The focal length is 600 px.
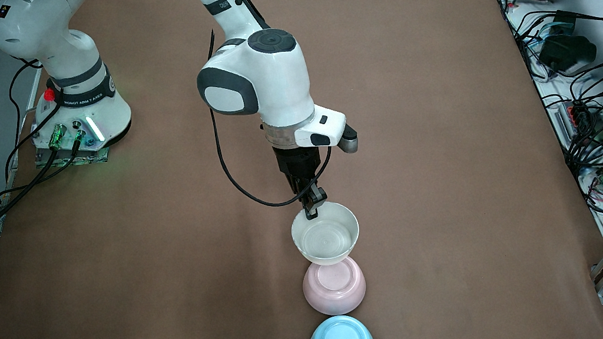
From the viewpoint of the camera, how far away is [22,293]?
116.2cm

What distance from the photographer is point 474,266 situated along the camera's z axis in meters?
1.145

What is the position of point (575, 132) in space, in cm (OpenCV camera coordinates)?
(59.0, -7.9, 129.2)

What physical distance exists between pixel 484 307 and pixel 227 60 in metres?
0.641

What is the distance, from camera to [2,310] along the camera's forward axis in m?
1.143

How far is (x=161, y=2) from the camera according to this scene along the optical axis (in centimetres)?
167.1

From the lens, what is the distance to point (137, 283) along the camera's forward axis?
1162 millimetres

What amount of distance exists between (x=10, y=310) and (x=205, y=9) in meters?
0.913

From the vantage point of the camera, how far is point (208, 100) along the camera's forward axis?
3.082ft

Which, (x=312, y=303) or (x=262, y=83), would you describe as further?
(x=312, y=303)

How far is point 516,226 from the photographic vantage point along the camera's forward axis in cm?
119.1

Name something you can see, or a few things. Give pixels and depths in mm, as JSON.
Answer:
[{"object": "white bowl", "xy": [314, 243], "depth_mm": 1092}, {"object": "pink bowl", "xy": [331, 281], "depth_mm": 1091}]

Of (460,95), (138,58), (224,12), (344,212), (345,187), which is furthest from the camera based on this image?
(138,58)

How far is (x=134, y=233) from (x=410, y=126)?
0.645m

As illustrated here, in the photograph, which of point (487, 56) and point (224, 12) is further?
point (487, 56)

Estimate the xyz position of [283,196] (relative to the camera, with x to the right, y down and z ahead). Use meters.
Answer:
(-0.038, 0.057, 1.264)

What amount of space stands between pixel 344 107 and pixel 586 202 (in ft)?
1.826

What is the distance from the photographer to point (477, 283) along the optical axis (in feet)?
3.689
